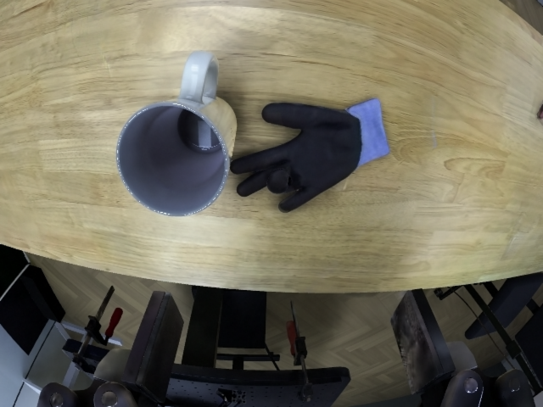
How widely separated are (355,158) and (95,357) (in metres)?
0.647

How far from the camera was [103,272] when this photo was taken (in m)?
1.307

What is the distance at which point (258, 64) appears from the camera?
0.245 metres

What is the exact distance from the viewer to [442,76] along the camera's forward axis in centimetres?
24.5

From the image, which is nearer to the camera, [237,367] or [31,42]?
[31,42]

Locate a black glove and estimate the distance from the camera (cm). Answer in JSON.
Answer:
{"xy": [330, 163], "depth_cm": 28.8}

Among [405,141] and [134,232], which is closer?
[405,141]

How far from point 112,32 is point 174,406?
2.331ft

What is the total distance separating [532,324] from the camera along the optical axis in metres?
0.841

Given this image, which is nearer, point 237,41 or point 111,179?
point 237,41

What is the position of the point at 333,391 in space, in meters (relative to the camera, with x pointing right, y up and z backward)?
(0.137, -0.413, -0.455)

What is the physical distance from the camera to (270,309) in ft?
4.738

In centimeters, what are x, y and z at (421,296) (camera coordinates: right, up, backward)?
(5.4, -3.4, -7.9)

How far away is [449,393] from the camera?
46 millimetres

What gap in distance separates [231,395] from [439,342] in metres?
0.518

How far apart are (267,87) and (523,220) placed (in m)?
0.562

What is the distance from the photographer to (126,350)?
0.064 meters

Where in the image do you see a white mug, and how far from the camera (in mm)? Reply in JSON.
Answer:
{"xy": [182, 181], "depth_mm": 224}

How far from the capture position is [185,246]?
0.358 m
